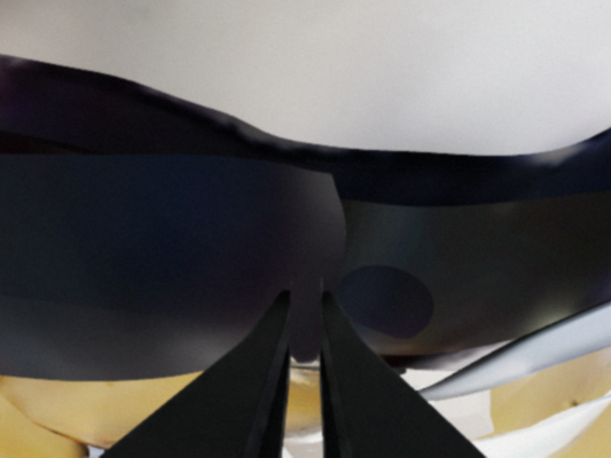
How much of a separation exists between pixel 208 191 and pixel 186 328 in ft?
0.190

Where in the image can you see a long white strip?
(562, 333)

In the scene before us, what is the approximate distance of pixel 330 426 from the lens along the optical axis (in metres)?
0.095

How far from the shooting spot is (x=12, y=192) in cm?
10.0

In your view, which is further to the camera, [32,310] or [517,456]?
[517,456]

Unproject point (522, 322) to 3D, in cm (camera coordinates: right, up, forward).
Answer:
(11.3, -4.9, 20.8)

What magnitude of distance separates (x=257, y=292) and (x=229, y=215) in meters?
0.028

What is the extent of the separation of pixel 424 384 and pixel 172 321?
7.62 inches

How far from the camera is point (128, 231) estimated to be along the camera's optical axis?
0.348ft

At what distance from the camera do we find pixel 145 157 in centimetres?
9.2

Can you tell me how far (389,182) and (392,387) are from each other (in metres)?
0.118

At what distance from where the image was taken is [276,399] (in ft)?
0.325

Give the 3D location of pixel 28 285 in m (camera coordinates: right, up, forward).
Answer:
(-0.086, -0.018, 0.122)

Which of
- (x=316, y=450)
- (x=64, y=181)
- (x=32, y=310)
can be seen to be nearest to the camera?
(x=64, y=181)

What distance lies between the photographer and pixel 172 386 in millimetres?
243

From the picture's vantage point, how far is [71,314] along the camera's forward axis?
0.428ft

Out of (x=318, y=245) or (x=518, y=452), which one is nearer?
(x=318, y=245)

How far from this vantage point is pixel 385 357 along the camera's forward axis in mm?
235
